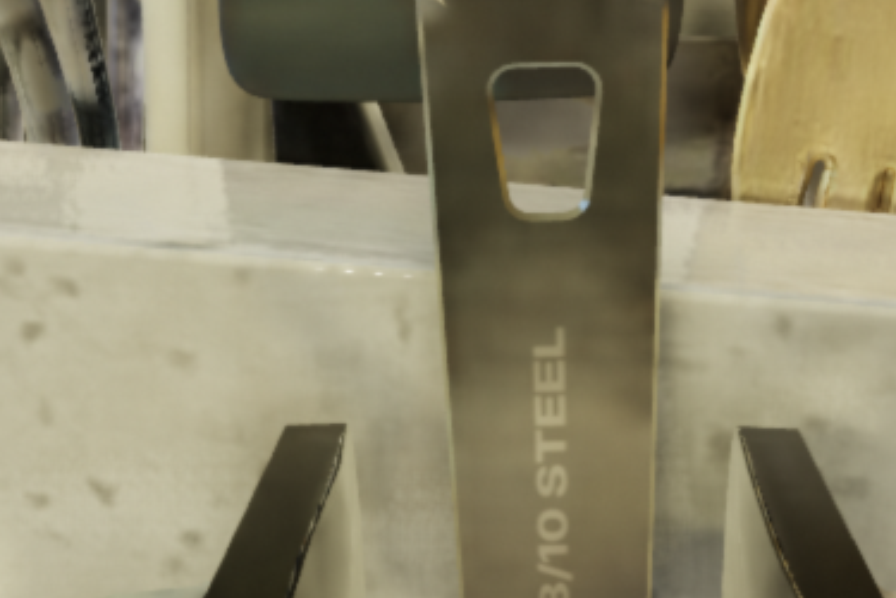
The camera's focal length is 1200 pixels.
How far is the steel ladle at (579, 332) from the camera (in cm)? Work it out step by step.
Physical size ≈ 2.2 cm
Edge pixels: (440, 332), (659, 332)
Apparent size = 659 - 440 = 219 px
Depth = focal length × physical size / apparent size = 1200 × 2.2 / 219 = 12.1 cm
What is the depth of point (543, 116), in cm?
25.5
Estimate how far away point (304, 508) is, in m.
0.100
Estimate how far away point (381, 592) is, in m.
0.134
